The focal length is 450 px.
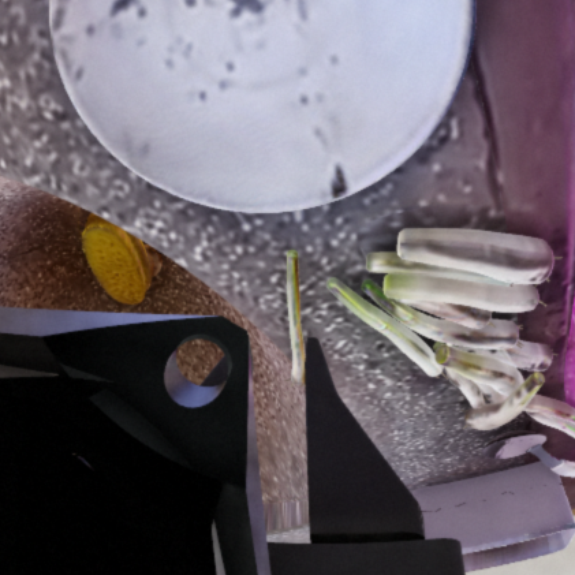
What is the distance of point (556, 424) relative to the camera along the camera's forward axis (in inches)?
8.85

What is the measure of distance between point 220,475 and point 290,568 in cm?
5.8

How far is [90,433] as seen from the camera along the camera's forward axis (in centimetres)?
1.6

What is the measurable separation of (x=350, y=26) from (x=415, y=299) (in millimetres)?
96

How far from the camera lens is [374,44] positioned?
10.3cm

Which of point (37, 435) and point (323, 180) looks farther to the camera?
point (323, 180)

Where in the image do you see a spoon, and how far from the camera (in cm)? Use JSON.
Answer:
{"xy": [523, 444], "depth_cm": 25.9}

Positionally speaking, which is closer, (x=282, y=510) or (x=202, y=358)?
(x=282, y=510)

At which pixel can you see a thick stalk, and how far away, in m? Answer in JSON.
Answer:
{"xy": [491, 256], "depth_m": 0.138}

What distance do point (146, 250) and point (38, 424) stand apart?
0.481m

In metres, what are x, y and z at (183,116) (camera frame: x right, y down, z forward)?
(-0.030, -0.048, 0.121)

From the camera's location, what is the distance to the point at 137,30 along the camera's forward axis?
4.08 inches

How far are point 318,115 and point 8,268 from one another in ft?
1.502

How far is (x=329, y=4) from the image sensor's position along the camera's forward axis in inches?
3.87

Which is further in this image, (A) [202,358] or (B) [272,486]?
(A) [202,358]

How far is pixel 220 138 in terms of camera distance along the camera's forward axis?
0.408ft

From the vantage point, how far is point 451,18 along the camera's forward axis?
8.8cm

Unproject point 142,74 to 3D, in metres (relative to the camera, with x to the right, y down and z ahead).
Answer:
(-0.041, -0.058, 0.112)

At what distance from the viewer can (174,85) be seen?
11.6 centimetres

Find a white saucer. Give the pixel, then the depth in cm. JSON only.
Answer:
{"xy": [190, 53], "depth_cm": 11.0}
